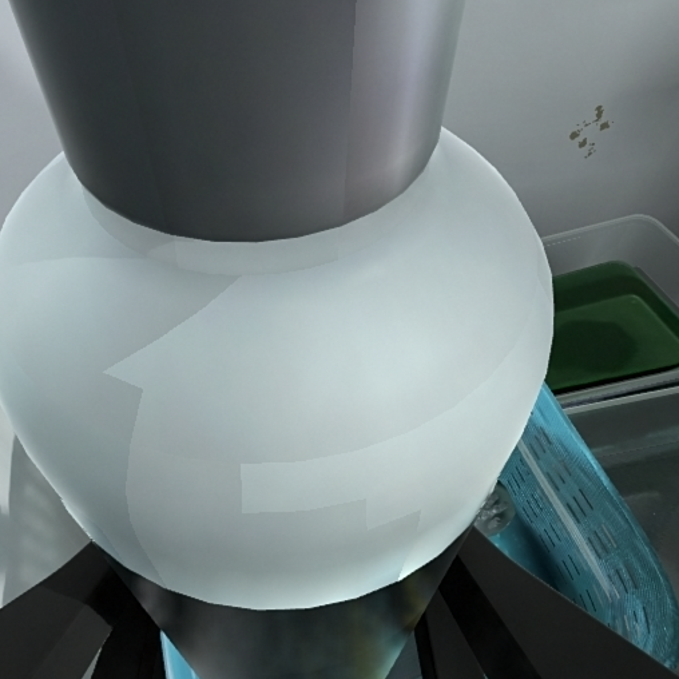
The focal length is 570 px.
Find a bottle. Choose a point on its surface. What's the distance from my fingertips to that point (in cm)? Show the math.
Where the fingertips would meet: pixel (285, 503), depth ≈ 11.5 cm
Bottle: pixel (211, 372), depth ≈ 3.4 cm
Ahead = object depth - fingertip depth = 3.4 - 11.5 = -8.1 cm
Right of the fingertips ≈ -0.6 cm
Down from the fingertips ≈ -3.3 cm
Total distance = sqrt(ahead^2 + right^2 + down^2) = sqrt((-8.1)^2 + (-0.6)^2 + (-3.3)^2) = 8.8 cm
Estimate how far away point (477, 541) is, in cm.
8.2
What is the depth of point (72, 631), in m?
0.069
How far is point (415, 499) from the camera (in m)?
0.036
